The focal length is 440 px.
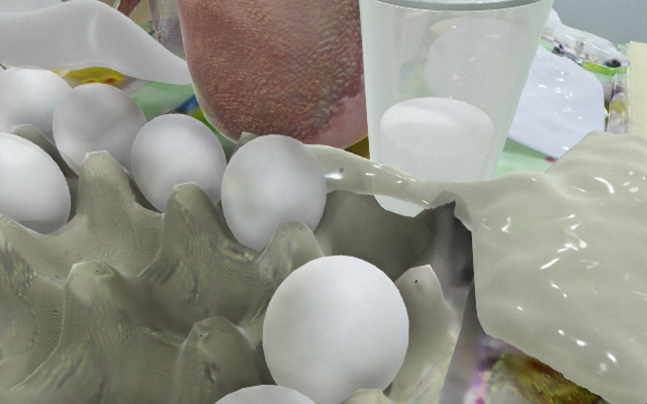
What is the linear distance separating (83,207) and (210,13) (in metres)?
0.107

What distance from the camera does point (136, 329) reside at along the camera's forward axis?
0.146 meters

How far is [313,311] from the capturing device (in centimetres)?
11.6

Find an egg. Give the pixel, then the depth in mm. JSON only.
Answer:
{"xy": [362, 344], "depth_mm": 113}

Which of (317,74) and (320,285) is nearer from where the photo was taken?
(320,285)

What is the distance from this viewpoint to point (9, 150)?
176 mm

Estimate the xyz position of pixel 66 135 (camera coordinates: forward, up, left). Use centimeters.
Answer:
(20.4, 3.1, 11.9)

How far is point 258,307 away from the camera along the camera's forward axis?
0.523ft

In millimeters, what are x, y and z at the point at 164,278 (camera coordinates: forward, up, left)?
(170, -29, 61)

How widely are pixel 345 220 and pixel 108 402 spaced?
111 mm

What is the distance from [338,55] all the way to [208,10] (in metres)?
0.065

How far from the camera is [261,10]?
0.199m

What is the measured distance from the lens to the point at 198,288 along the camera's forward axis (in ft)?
0.592

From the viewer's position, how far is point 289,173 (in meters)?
0.173

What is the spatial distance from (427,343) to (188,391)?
0.246 ft

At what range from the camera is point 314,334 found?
0.114m

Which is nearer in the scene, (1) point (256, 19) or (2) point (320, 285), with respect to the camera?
(2) point (320, 285)

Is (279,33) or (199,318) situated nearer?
(199,318)
